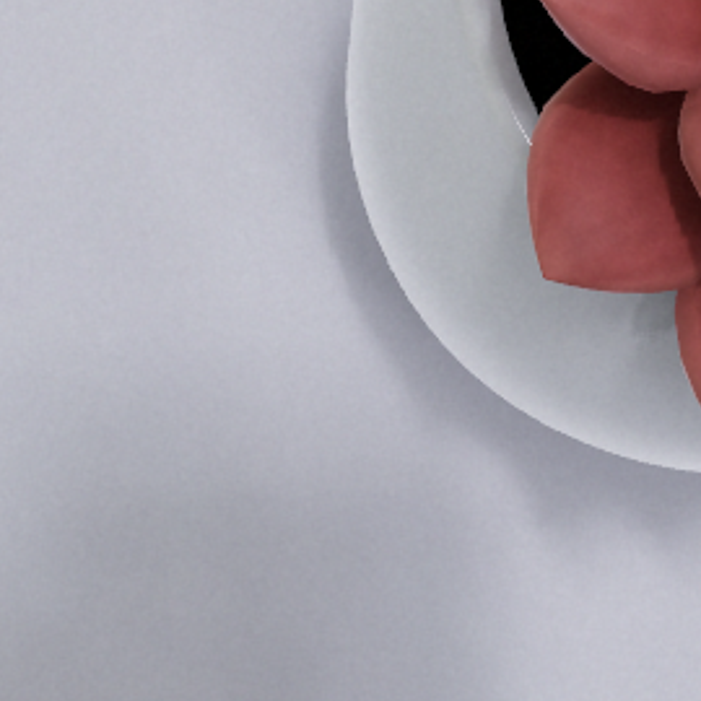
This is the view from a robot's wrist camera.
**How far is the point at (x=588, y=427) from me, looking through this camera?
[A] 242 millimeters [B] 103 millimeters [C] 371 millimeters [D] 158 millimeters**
B

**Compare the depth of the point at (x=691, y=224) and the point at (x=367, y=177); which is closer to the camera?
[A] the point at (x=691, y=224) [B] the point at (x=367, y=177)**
A

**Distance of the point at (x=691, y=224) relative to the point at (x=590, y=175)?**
7 millimeters

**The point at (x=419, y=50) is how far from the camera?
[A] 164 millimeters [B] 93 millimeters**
B

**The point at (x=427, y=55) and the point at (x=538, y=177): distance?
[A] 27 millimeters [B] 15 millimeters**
B

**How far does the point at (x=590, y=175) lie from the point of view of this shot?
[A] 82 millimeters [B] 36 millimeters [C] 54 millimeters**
A

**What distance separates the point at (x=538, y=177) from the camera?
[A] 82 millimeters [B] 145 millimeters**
A

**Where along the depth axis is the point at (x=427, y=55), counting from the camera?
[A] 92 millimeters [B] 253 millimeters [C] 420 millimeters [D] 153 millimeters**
A

